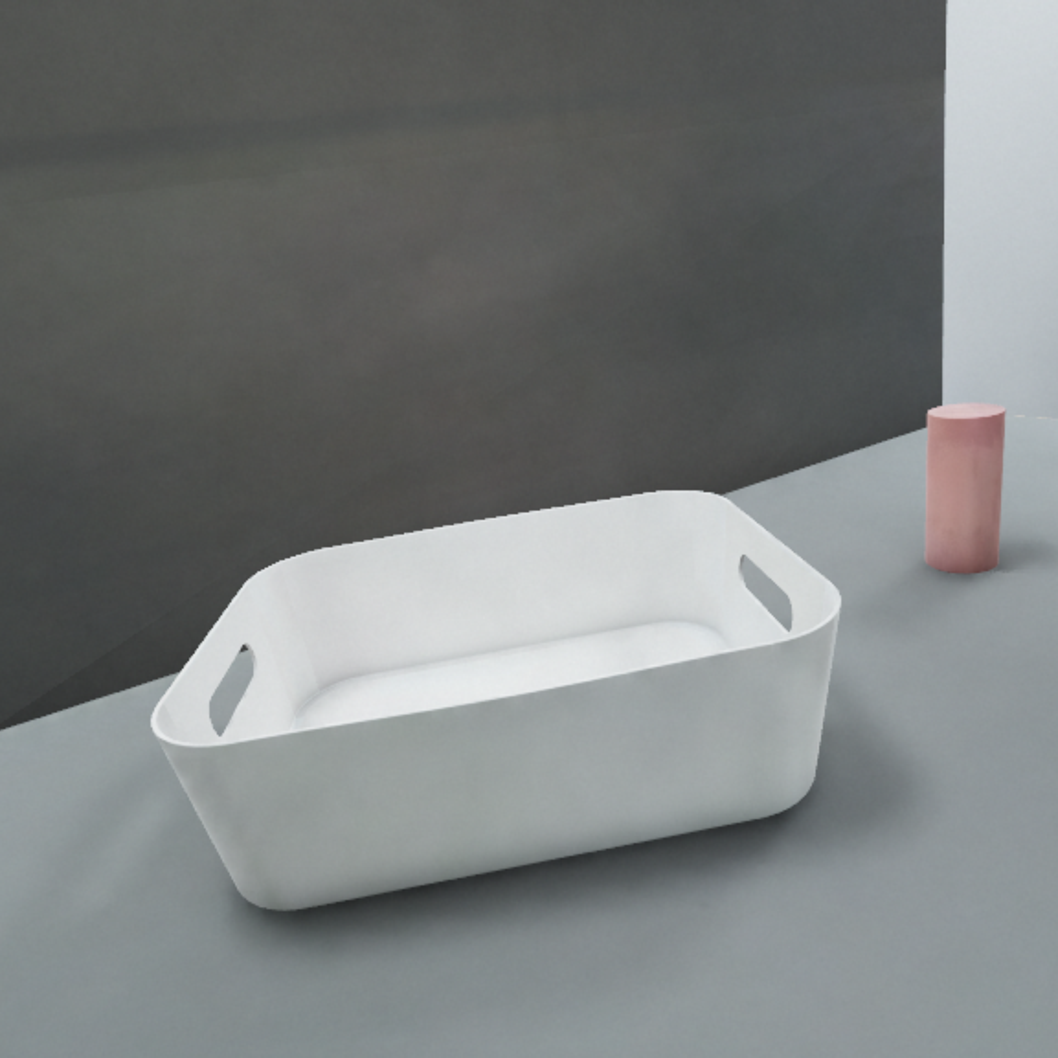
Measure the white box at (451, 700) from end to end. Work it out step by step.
True size ~ 24.9 cm
Opposite edges: (167, 757), (837, 625)
Size in the image = sqrt((837 - 167)**2 + (757 - 625)**2) = 683 px
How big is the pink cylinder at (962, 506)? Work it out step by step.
True size ~ 11.0 cm
Opposite edges: (959, 572), (967, 404)
Size in the image = sqrt((967 - 959)**2 + (572 - 404)**2) = 168 px
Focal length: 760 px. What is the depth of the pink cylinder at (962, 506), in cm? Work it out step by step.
Depth = focal length * true size / size in the image = 760 * 11.0 / 168 = 49.8 cm
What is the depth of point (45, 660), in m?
0.522
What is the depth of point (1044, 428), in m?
0.785
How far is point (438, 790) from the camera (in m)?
0.286
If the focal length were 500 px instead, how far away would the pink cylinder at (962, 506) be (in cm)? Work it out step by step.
Depth = focal length * true size / size in the image = 500 * 11.0 / 168 = 32.7 cm
